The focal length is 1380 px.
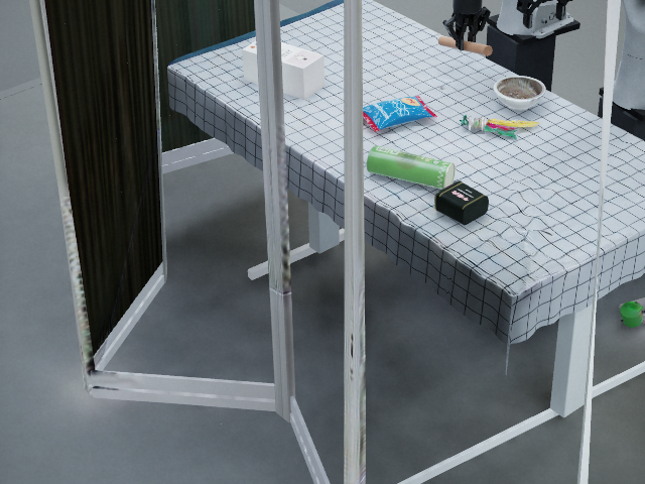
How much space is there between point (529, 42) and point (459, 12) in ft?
1.412

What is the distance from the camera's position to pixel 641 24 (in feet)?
11.276

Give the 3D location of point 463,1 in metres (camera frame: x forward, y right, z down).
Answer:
(3.497, 0.355, -0.607)

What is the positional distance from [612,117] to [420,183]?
650 millimetres

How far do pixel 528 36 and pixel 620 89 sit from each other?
0.420 metres

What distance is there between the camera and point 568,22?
3.948 meters

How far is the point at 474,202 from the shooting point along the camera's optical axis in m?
3.133

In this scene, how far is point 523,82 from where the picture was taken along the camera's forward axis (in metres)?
3.619

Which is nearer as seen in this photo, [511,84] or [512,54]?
[511,84]

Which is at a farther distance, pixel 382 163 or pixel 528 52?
pixel 528 52

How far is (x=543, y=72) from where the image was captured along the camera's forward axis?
157.29 inches

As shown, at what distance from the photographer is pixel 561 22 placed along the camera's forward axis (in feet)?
12.954

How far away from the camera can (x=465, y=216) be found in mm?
3130

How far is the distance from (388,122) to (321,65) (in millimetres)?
296

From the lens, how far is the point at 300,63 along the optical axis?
3615mm

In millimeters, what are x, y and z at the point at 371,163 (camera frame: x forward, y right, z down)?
(3299, 116, -186)

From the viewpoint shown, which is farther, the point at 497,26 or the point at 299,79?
the point at 497,26
